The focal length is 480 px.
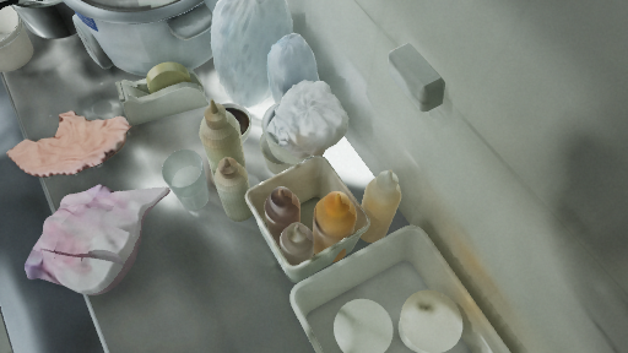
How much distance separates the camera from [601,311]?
1.965 ft

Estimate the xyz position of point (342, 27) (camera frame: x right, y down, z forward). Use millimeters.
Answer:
(52, -267, 861)

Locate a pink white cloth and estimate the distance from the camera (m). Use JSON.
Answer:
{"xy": [74, 256], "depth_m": 0.898}

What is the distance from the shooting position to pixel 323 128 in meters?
0.839

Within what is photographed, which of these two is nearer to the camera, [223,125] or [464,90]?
[464,90]

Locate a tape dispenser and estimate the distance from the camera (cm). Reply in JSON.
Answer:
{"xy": [152, 94], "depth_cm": 106.7}

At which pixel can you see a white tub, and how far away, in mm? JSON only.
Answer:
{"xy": [433, 315], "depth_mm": 826}

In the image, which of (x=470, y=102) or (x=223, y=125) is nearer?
(x=470, y=102)

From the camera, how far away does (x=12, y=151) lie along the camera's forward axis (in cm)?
105.6

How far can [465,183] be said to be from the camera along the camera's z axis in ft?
2.425

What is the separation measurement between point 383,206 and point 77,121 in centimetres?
73.1

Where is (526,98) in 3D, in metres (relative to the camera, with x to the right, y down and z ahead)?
(0.242, -0.089, 0.546)

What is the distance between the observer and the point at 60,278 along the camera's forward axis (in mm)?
888

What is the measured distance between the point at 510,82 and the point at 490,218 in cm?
24.4

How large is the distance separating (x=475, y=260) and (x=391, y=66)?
367mm

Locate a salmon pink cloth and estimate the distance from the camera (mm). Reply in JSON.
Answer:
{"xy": [96, 141], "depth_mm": 1068}

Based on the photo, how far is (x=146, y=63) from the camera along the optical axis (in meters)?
1.075

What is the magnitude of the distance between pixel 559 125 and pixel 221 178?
55.2cm

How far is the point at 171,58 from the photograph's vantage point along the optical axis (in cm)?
107.4

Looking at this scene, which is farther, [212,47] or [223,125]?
[212,47]

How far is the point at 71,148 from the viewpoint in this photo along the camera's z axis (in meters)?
1.061
